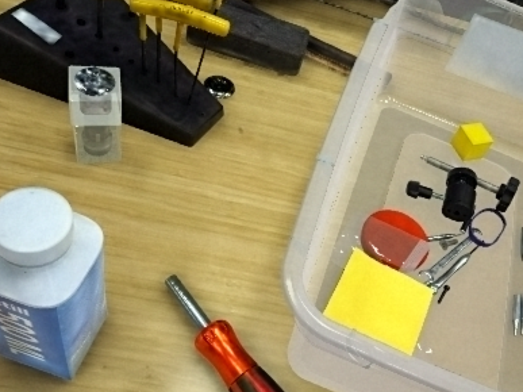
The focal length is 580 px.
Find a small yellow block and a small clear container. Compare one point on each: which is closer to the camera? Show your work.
Small yellow block: at (462, 141), depth ≈ 59.8 cm
Small clear container: at (88, 106), depth ≈ 43.7 cm
Compare the depths: 43.7 < 59.8
Answer: small clear container
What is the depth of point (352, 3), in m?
0.729
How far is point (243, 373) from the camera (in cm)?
39.4
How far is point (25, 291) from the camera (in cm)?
29.5
